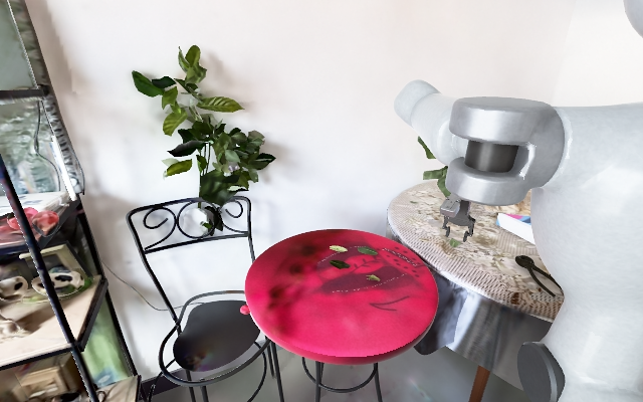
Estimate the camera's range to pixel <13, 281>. 87.4 centimeters.
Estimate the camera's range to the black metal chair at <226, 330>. 102.5 centimeters.
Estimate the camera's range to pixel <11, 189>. 60.6 centimeters.
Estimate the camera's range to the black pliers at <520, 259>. 83.8 centimeters.
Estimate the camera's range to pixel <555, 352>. 47.7 centimeters.
